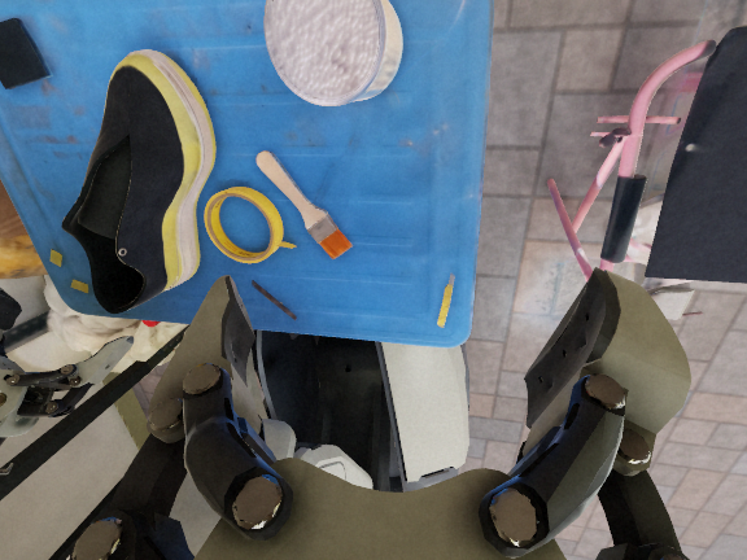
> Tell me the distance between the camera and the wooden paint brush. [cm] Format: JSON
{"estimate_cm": 38.4}
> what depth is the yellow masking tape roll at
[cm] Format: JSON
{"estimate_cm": 36.3}
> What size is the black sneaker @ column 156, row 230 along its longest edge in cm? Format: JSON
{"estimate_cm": 26.6}
